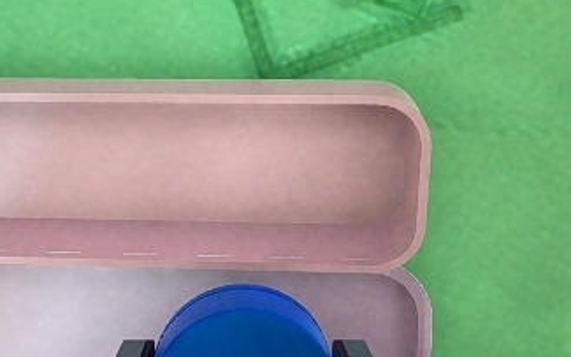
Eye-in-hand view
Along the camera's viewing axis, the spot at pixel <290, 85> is 22 cm out.
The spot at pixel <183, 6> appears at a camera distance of 25 cm.
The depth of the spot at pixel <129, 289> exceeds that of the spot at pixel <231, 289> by 3 cm.
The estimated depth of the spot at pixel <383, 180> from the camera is 24 cm.
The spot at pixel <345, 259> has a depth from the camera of 23 cm.
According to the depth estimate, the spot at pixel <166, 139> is 23 cm from the camera.
